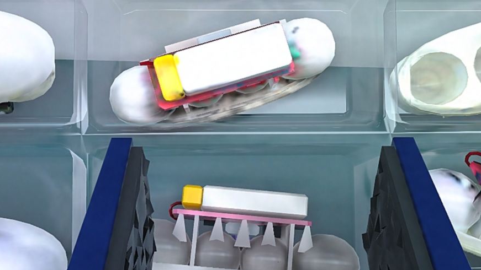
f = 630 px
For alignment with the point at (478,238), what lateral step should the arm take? Measured sideways from the fingers, the position of the point at (478,238) is 54 mm right.
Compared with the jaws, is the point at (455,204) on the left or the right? The point at (455,204) lies to the gripper's right.
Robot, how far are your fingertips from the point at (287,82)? Straight-line range from the fingertips to the point at (287,82): 57 mm.
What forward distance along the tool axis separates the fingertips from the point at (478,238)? In the pointing direction, the distance still to close between the jaws and the point at (478,238) is 18 mm.
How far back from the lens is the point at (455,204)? The camera is separated from the point at (455,204) by 149 mm.
